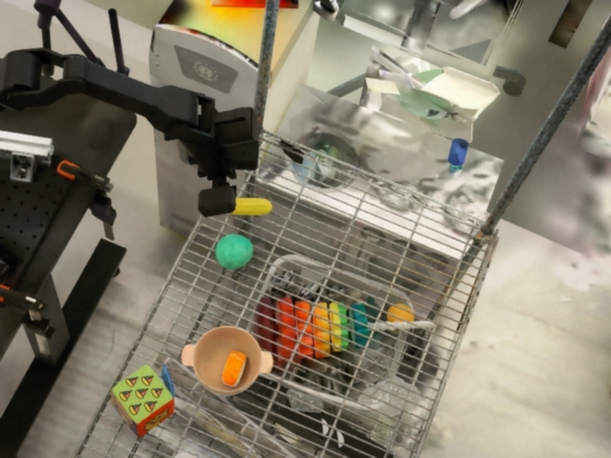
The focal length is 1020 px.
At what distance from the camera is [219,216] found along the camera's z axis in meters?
2.525

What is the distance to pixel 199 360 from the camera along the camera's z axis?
1.789 m

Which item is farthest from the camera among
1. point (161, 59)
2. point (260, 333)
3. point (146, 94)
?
point (260, 333)

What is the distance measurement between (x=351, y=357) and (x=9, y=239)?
86.2cm

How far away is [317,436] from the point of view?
225.1 centimetres

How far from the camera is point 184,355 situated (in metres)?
1.753

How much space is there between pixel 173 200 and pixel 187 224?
0.106 metres

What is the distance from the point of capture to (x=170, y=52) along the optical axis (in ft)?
6.581

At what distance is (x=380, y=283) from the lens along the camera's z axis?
2410mm

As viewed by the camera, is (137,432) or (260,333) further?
(260,333)

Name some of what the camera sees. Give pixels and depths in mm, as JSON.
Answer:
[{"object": "yellow corn toy", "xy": [250, 203], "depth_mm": 1926}, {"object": "pink bowl", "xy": [226, 338], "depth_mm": 1809}, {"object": "green ball", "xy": [229, 247], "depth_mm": 1845}, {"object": "toy cube", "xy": [142, 401], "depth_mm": 1680}]

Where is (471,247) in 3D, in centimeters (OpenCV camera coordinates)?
(33.2, 3.7, 204.4)

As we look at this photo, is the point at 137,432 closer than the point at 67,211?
Yes

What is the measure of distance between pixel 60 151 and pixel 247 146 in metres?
0.399

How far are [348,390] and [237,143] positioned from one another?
486 millimetres

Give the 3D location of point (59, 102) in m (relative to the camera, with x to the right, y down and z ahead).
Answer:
(-0.473, -0.244, 1.966)

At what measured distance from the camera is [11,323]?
1760 millimetres

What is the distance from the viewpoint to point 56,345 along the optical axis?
2359 mm
